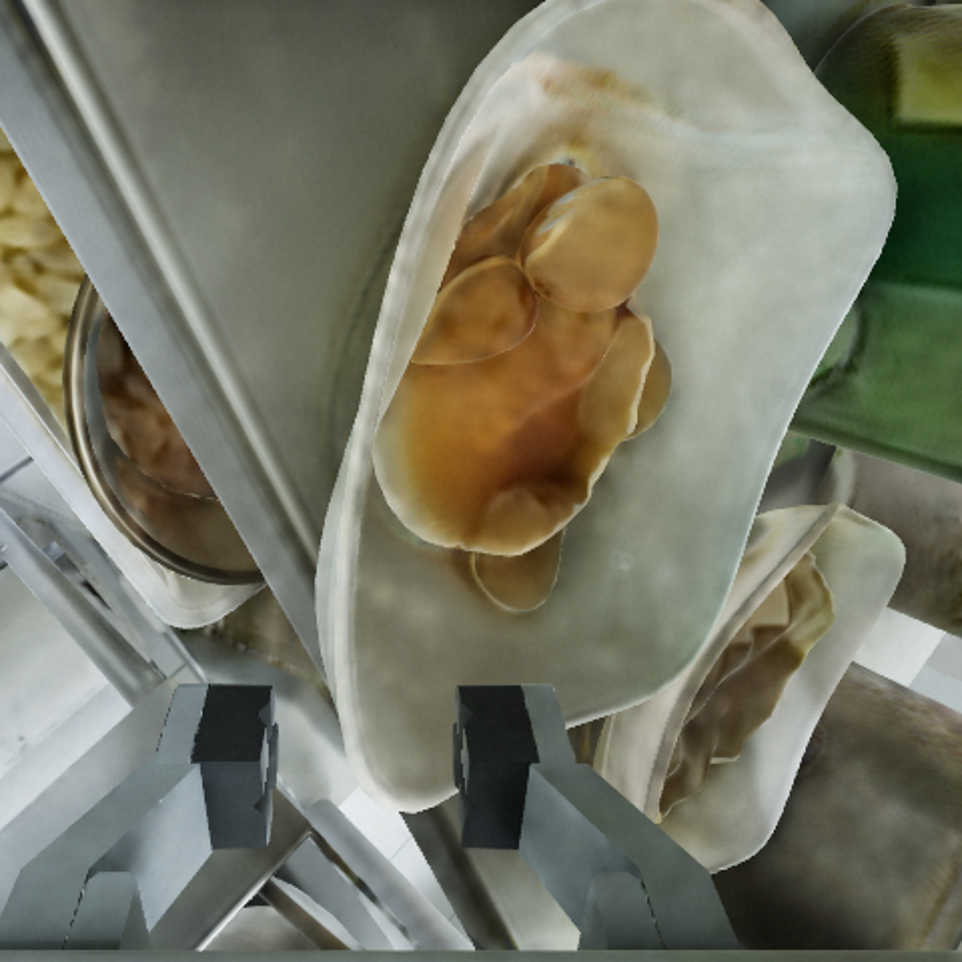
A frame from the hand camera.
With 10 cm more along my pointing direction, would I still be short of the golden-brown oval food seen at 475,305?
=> no
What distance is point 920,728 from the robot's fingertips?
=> It's 33.0 cm.
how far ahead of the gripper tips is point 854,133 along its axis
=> Point 854,133: 8.9 cm.
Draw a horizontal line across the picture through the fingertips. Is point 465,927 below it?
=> Yes.
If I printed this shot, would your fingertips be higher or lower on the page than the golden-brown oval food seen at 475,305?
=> The fingertips are lower in the shot.
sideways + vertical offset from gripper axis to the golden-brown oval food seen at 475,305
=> Shift 2.1 cm to the right and 5.0 cm up.
